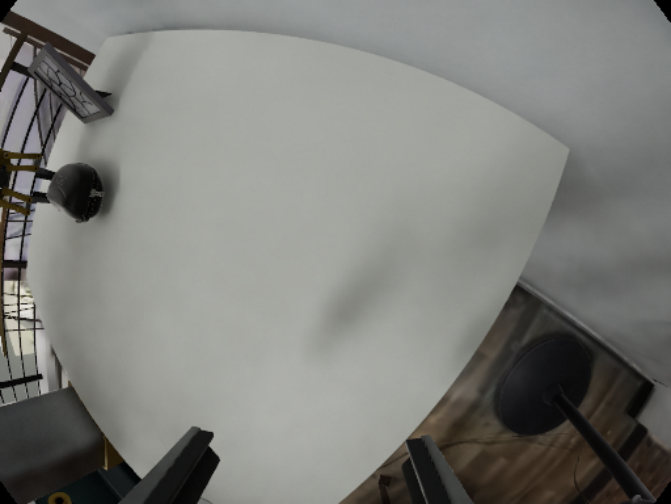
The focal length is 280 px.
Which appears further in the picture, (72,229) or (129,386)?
(72,229)

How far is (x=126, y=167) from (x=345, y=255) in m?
0.28

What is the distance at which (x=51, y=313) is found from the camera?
0.33 meters

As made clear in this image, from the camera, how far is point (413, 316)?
0.17 m

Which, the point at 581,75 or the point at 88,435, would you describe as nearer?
the point at 581,75

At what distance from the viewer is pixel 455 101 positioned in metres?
0.17

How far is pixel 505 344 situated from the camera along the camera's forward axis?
2.623ft

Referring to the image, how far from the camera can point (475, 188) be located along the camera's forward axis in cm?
16.4

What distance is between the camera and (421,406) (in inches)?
6.61

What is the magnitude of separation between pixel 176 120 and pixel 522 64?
30.2 centimetres

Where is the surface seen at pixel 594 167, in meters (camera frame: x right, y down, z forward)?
(0.194, -0.063, 0.139)

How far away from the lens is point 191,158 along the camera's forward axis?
0.23 m

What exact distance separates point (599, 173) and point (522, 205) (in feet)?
0.28

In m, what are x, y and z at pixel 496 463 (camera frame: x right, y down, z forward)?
(0.647, 0.853, 0.766)

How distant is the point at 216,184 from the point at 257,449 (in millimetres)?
236

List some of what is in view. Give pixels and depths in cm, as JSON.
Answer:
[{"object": "black glasses case", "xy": [87, 196], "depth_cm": 22.6}]

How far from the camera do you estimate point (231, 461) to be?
8.21 inches

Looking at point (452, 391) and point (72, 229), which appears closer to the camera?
point (72, 229)
